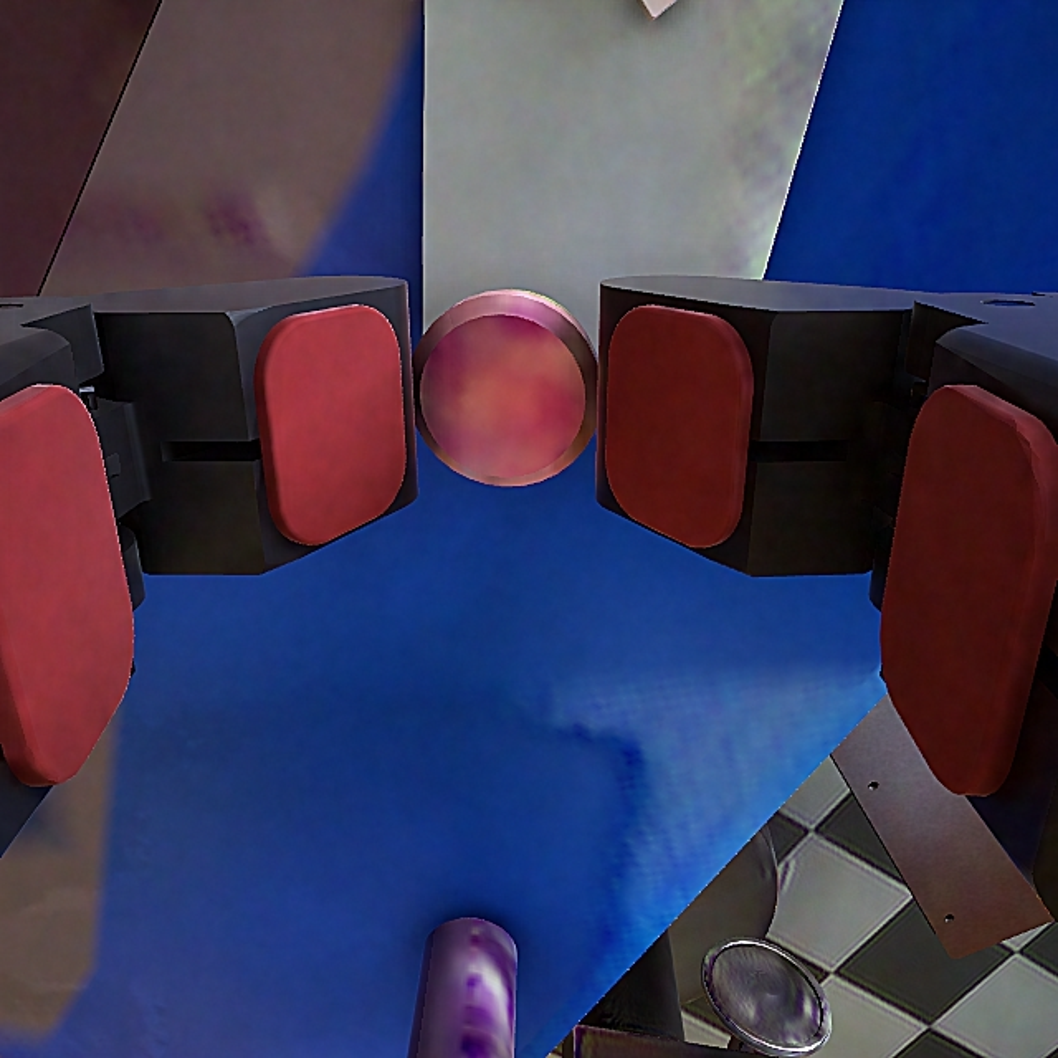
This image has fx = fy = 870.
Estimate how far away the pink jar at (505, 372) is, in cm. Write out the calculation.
Actual size ≈ 3.6 cm
Endpoints: (505, 289), (505, 485)
Apparent size = 485 - 289 = 196 px
Depth = focal length · actual size / apparent size = 870 · 3.6 / 196 = 16.0 cm
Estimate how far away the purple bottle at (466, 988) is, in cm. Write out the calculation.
Actual size ≈ 3.1 cm
Endpoints: (416, 987), (515, 989)
Apparent size = √((515 - 416)² + (989 - 987)²) = 99 px
Depth = focal length · actual size / apparent size = 870 · 3.1 / 99 = 27.2 cm
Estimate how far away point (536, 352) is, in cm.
15.3
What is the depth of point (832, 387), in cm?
11.6
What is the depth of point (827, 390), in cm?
11.6
